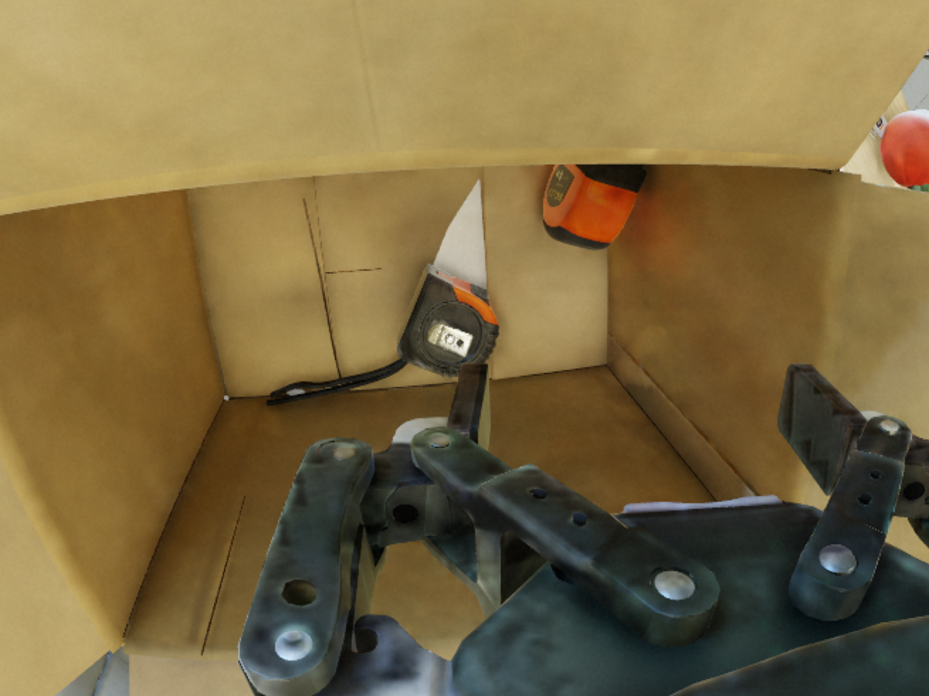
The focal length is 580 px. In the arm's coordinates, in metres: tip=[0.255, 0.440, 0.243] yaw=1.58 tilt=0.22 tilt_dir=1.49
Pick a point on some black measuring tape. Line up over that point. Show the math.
Black measuring tape: at (427, 332)
Where the gripper would land: (489, 203)
Gap right in the image ≈ -0.051 m
Gap up in the image ≈ -0.088 m
Image right, in the arm's axes = (cos(yaw), sin(yaw)) = (cos(1.58), sin(1.58)) = (-0.009, 1.000)
Image up, in the arm's axes = (-sin(yaw), cos(yaw)) = (-1.000, -0.009)
Move = gap right * image right + gap up * image up = -0.051 * (-0.009, 1.000) + (-0.088) * (-1.000, -0.009) = (0.088, -0.050) m
Goal = tip + move = (0.255, 0.440) + (0.088, -0.050) = (0.343, 0.390) m
Distance to move = sqrt(0.088^2 + (-0.050)^2) = 0.101 m
Lined up before moving (within 0.02 m)? 0.101 >= 0.02, so no
